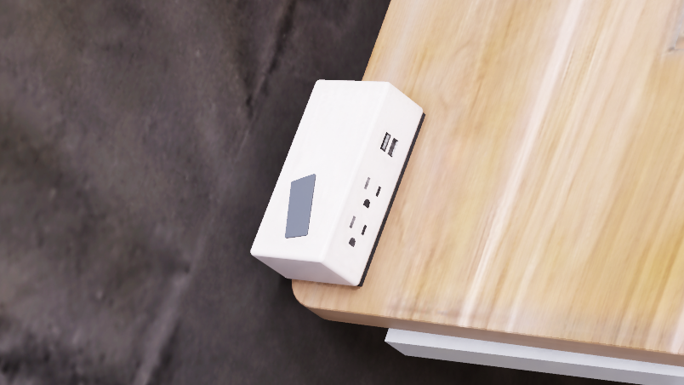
### Need depth of the point at [677, 115] from the camera. [m] A rough figure will do.
1.6m

### What's the z-distance of the white power strip at [316, 232] from the camera (m)? A rough figure will do.
1.7m

### Judging from the image, how far is the point at [677, 115] from the point at [256, 258] (m)? A rough figure will do.
0.3m

### I'd like the distance from the camera to the point at [256, 258]. [m] A rough figure will do.
1.8m

### How far does the point at [173, 39] lie from the point of view of this shot (m)? A rough figure will do.
1.7m

### Could you tell me how far apart the point at [665, 256] and the point at [173, 39] really are (m)? A rough figure will do.
0.4m

